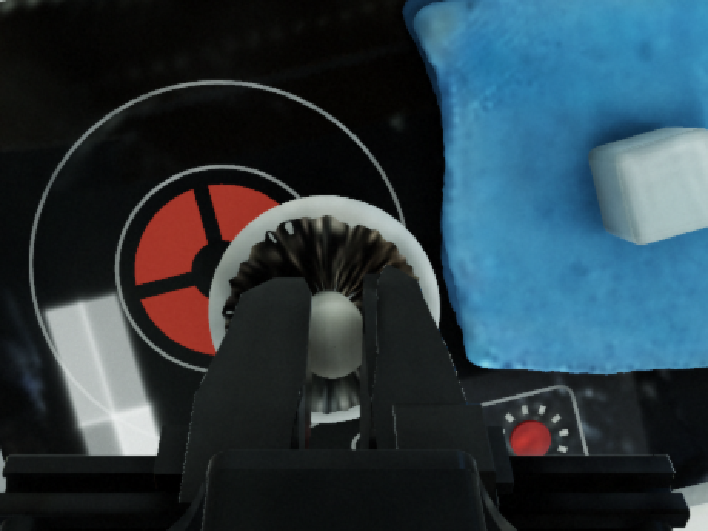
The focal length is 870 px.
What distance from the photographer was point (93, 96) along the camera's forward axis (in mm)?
236

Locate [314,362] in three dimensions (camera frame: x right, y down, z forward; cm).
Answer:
(-0.7, 1.7, 15.1)

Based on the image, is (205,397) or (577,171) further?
(577,171)

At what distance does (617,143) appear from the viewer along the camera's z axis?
22.9 cm

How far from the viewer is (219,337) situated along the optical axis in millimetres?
169

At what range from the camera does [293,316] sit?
14.6 cm

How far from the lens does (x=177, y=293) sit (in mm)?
247

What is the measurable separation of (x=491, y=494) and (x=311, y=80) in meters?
0.150

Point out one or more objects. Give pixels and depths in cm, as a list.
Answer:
- block (653, 166): 21.5 cm

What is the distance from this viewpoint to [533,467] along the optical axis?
0.426 feet

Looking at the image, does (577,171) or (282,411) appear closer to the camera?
(282,411)

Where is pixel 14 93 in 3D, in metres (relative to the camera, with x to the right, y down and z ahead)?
(-0.094, -0.048, 0.235)

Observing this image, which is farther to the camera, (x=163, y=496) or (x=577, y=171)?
(x=577, y=171)

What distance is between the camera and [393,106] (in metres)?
0.241

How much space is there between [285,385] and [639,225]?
4.80 inches

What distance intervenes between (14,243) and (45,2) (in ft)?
0.221

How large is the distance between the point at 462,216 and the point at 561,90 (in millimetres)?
43

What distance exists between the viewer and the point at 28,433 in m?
0.251
